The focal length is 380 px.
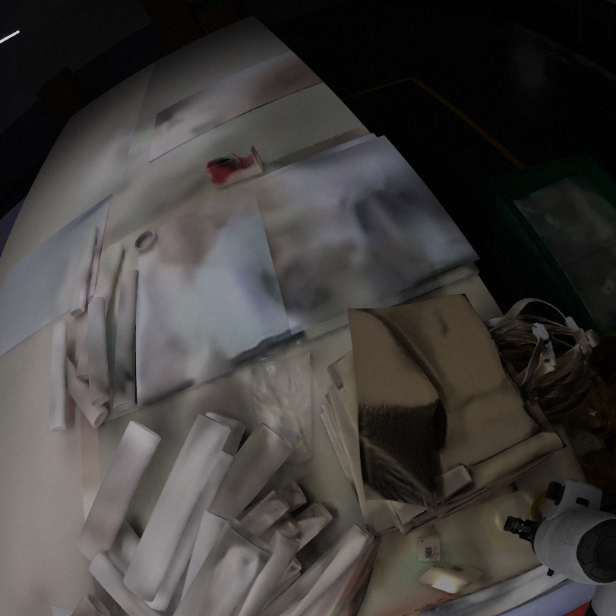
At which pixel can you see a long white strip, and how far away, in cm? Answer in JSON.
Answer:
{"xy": [454, 611], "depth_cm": 49.9}

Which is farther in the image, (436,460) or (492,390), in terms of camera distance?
(492,390)

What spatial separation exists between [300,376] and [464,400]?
0.397 meters

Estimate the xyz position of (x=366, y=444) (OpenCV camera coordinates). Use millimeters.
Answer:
(92, 213, 558)

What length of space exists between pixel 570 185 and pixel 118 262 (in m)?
1.950

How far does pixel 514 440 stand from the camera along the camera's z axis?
19.41 inches

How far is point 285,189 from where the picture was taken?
1220 millimetres

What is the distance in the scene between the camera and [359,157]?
46.85 inches

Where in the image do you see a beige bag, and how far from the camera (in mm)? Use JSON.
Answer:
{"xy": [462, 406], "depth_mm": 552}

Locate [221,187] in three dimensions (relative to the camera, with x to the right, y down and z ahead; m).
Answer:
(-0.334, -0.471, 1.387)

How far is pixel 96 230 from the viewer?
154.1 cm

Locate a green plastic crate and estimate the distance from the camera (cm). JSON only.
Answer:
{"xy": [557, 290], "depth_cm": 117.3}

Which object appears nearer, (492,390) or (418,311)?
(492,390)

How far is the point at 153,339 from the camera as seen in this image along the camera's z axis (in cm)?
107.1

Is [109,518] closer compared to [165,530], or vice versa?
[165,530]

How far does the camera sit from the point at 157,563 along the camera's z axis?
21.72 inches

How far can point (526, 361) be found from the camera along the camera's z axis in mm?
695

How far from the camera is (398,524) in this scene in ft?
1.724

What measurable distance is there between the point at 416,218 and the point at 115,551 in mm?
1172

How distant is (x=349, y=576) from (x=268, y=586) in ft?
0.510
